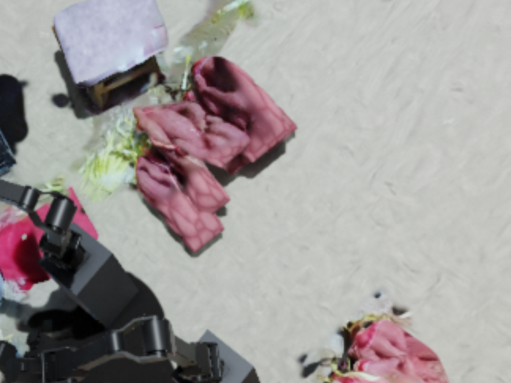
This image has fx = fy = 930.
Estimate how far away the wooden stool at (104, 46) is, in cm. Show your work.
True span ≈ 31.7 cm
Edges: (66, 64), (163, 20)
Span in pixels = sqrt((163 - 66)^2 + (64 - 20)^2) = 107 px
Depth = focal length * true span / span in pixels = 930 * 31.7 / 107 = 275.5 cm
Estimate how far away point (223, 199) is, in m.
2.61
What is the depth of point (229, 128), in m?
2.60
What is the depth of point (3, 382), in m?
2.29
